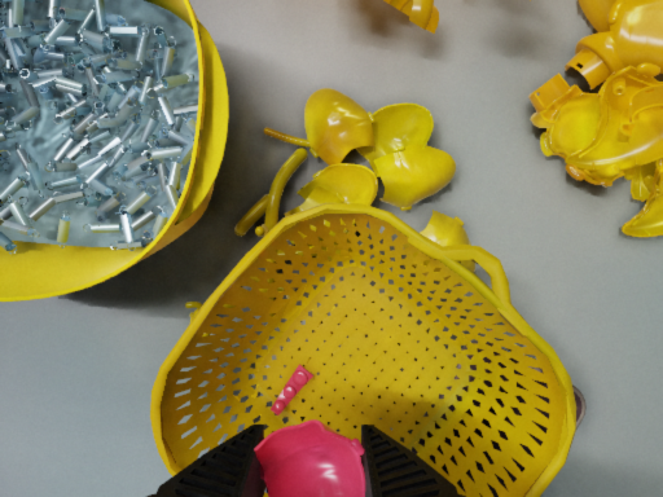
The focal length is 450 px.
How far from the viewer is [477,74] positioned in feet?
0.880

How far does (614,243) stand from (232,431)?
253 millimetres

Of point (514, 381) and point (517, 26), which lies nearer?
point (514, 381)

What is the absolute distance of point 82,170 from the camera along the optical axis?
241mm

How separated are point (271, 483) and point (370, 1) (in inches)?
10.03

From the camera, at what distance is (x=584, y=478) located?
28.9 cm

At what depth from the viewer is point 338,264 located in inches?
11.02

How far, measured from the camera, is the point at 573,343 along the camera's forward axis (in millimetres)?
282

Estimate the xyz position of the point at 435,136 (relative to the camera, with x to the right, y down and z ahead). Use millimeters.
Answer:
(62, -67, 272)

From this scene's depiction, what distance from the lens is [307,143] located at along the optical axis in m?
0.268

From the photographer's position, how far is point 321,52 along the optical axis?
26.9cm

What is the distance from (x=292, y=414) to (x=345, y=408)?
0.034 metres

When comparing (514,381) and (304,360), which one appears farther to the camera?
(304,360)

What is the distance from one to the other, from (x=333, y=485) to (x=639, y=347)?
0.221 meters

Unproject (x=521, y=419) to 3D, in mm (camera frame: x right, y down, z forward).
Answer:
(95, 86, 228)

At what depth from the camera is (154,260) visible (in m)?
0.282

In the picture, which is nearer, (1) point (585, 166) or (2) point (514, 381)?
(2) point (514, 381)
